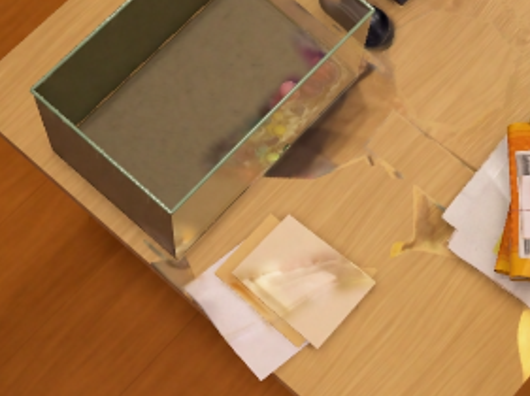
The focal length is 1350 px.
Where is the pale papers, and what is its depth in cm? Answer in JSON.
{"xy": [304, 297], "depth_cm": 173.7}
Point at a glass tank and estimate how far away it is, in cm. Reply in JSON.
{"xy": [225, 95], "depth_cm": 179.8}
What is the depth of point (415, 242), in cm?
179.2
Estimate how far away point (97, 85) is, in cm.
171.7
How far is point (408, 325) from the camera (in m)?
1.755
